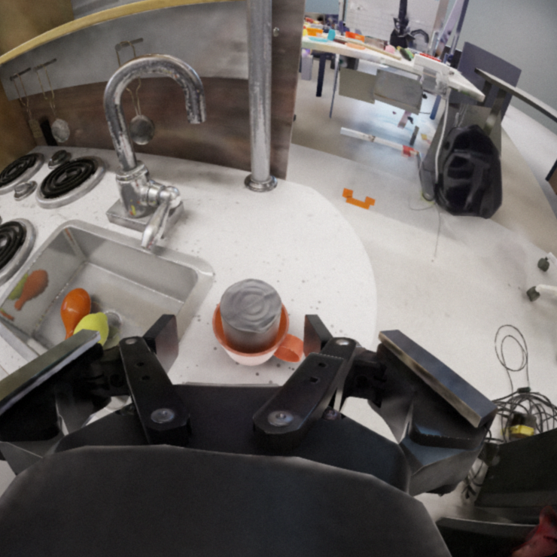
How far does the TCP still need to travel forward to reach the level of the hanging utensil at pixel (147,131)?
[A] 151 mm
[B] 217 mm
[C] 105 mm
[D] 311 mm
B
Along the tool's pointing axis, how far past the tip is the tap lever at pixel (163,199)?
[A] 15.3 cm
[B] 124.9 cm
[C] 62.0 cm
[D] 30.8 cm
A
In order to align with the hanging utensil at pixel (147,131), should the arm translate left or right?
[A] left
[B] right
A
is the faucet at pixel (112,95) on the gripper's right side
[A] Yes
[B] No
B
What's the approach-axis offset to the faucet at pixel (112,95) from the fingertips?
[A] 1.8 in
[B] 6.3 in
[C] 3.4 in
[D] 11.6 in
C
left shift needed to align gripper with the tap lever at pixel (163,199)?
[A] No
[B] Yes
B
